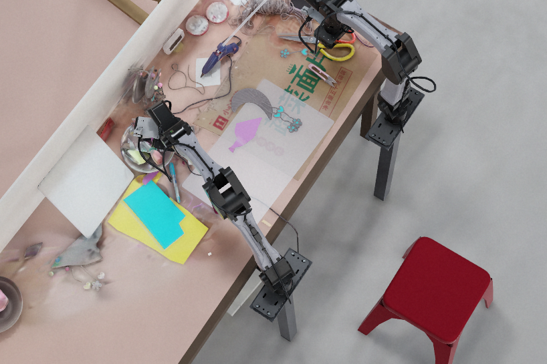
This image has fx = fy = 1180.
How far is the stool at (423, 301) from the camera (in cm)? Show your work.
Physical size ≈ 26.5 cm
Edges: (391, 281), (464, 326)
Apparent size = √((464 - 391)² + (326 - 281)²) = 86 px
Distance = focal length × physical size / apparent size = 1180 × 26.5 / 86 = 363.6 cm
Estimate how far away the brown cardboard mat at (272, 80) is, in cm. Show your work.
Physical size ≈ 36.2 cm
Edges: (238, 59), (336, 121)
Apparent size = √((336 - 238)² + (121 - 59)²) = 116 px
Distance = focal length × physical size / apparent size = 1180 × 36.2 / 116 = 368.2 cm
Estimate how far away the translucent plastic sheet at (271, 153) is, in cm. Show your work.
Physical size ≈ 25.2 cm
Edges: (230, 123), (296, 172)
Apparent size = √((296 - 230)² + (172 - 123)²) = 82 px
Distance = focal length × physical size / apparent size = 1180 × 25.2 / 82 = 362.6 cm
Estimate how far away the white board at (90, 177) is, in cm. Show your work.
Physical size ≈ 23.8 cm
Edges: (62, 213), (112, 151)
Apparent size = √((112 - 62)² + (213 - 151)²) = 80 px
Distance = focal length × physical size / apparent size = 1180 × 23.8 / 80 = 351.1 cm
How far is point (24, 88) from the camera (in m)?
3.672
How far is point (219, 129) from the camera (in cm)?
356.3
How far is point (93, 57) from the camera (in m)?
3.685
